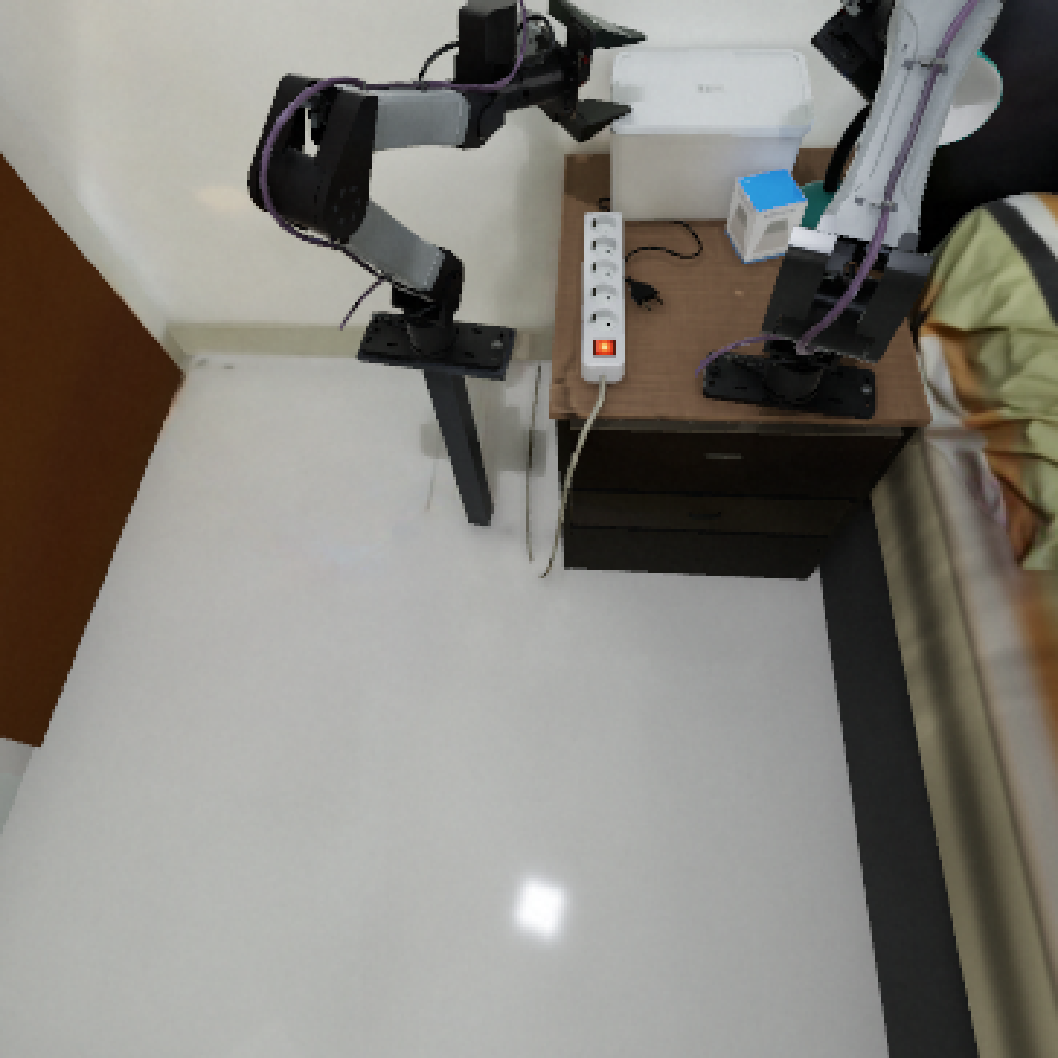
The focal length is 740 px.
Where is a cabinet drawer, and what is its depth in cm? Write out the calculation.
Position in the image: (771, 524)
Edge pixels: (572, 510), (839, 519)
Apparent size = sqrt((839 - 572)**2 + (519 - 510)**2) = 267 px
Actual size ~ 40.3 cm
Distance = focal length * actual size / apparent size = 740 * 40.3 / 267 = 111.7 cm
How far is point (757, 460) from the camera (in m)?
0.985
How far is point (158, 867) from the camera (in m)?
1.212
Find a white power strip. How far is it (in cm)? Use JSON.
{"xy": [603, 277], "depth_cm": 101.9}
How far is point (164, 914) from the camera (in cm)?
117.6
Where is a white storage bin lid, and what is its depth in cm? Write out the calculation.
Position in the image: (757, 91)
Edge pixels: (610, 93), (810, 93)
Apparent size = 810 - 610 = 200 px
Actual size ~ 25.8 cm
Distance = focal length * actual size / apparent size = 740 * 25.8 / 200 = 95.5 cm
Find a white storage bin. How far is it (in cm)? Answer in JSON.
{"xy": [693, 178], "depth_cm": 101.5}
